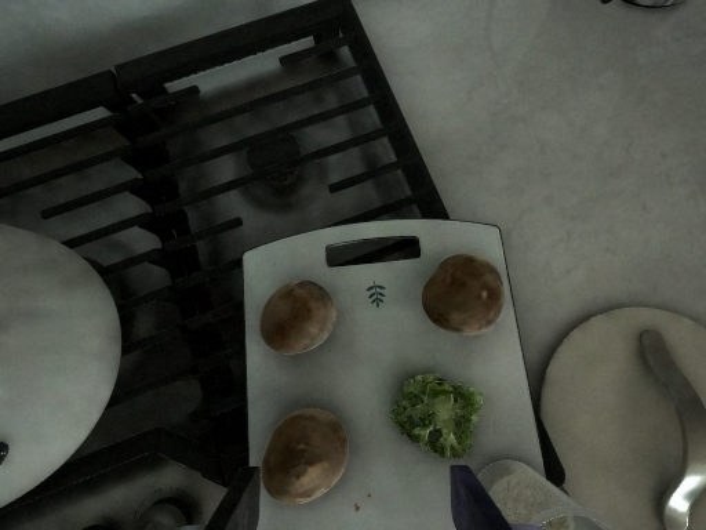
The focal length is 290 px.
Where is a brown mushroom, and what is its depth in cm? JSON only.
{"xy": [472, 285], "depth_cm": 18.6}
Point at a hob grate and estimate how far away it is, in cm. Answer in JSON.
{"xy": [134, 77], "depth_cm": 27.9}
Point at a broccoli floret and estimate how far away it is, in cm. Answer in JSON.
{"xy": [436, 410], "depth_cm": 18.8}
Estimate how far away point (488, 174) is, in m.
0.31
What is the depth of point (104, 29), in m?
0.30
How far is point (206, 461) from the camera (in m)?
0.22
